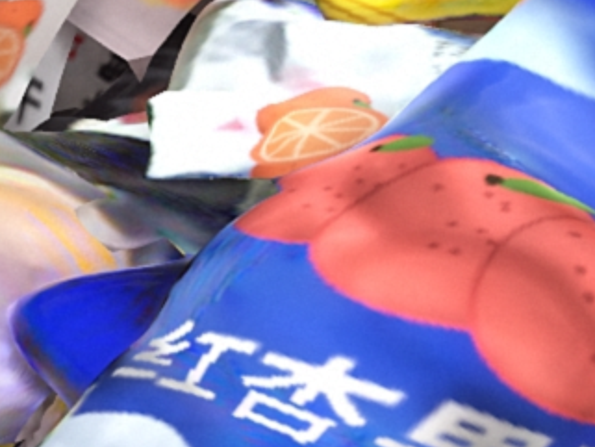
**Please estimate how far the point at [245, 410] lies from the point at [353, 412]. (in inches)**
0.9

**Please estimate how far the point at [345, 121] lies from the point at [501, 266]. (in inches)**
2.7

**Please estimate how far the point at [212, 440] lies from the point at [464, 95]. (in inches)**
4.3

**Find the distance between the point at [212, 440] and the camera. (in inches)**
19.0

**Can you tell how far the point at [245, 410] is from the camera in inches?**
19.1

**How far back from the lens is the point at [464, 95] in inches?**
20.9

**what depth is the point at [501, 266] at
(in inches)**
20.0

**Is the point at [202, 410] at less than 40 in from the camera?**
Yes.

